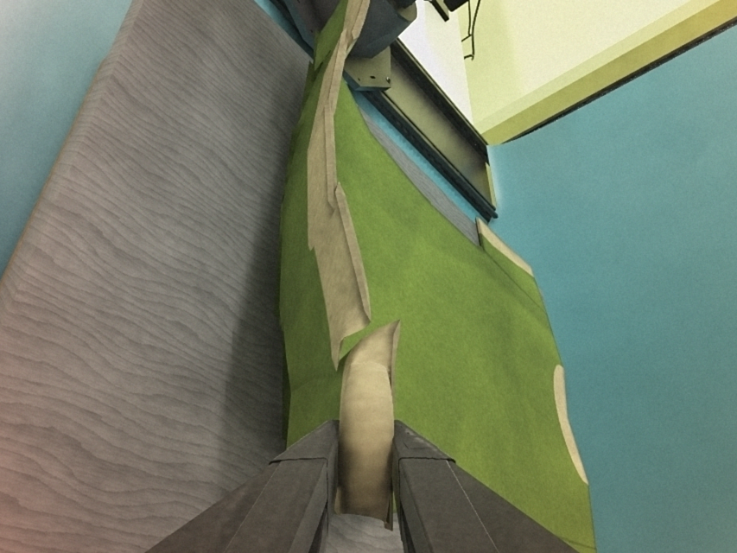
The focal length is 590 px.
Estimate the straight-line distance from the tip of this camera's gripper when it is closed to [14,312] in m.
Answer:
0.126

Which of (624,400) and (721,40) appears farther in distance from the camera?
(721,40)

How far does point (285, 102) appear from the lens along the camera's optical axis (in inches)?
14.94

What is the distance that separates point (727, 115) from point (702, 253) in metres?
0.212

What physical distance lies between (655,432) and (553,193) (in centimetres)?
39.8

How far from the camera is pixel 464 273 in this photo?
496 mm

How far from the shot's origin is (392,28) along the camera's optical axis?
67.2 cm

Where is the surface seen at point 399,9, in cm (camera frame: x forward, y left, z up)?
(66.2, -3.5, 30.0)

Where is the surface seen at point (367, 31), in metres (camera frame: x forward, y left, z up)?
(0.667, 0.001, 0.277)

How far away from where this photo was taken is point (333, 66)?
28.7cm

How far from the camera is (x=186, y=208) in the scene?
27.4 centimetres

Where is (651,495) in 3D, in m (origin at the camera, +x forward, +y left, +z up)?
(0.631, -0.304, -0.235)

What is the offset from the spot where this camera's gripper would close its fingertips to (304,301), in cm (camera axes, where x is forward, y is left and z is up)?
(9.5, 2.6, 3.2)

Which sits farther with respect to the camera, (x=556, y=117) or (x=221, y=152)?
(x=556, y=117)

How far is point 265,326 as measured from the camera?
0.939 ft

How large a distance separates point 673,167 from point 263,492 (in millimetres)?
841

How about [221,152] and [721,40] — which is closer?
[221,152]

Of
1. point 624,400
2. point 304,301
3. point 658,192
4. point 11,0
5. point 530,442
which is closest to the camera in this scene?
point 304,301

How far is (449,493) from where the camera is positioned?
0.108m

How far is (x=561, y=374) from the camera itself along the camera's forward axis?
0.598m

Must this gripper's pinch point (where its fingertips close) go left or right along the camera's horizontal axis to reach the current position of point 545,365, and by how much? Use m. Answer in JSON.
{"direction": "right", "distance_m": 0.173}

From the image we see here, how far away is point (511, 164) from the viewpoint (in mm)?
994

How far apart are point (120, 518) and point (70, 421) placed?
0.119 ft

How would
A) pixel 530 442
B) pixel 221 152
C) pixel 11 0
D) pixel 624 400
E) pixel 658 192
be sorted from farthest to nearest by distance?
pixel 658 192 → pixel 624 400 → pixel 530 442 → pixel 11 0 → pixel 221 152

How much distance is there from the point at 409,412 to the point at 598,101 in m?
0.780

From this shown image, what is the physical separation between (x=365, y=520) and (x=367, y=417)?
6.90 inches

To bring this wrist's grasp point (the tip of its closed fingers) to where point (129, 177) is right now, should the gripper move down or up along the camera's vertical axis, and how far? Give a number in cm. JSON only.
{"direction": "up", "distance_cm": 8.4}
